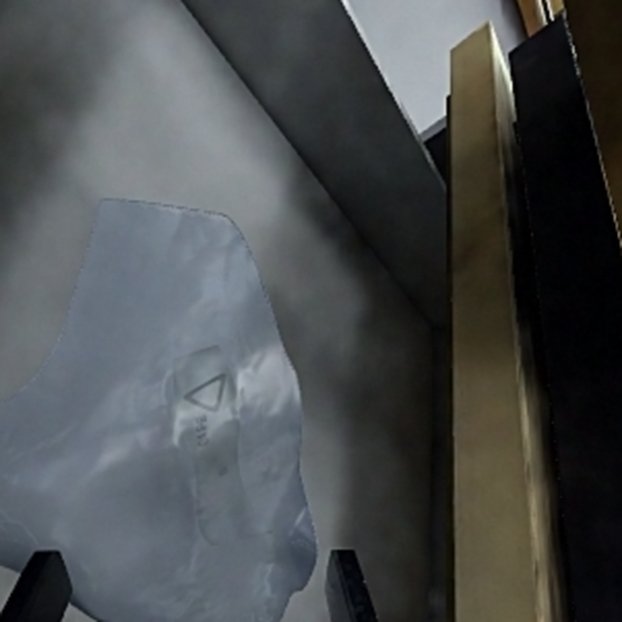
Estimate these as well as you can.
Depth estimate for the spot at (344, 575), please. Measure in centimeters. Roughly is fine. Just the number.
10
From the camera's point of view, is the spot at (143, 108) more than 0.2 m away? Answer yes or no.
Yes.
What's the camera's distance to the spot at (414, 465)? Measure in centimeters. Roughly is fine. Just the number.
45
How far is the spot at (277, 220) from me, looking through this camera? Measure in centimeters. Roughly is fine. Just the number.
39
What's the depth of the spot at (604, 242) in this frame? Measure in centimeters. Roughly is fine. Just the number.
27
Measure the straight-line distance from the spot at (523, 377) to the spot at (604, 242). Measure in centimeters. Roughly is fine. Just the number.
9
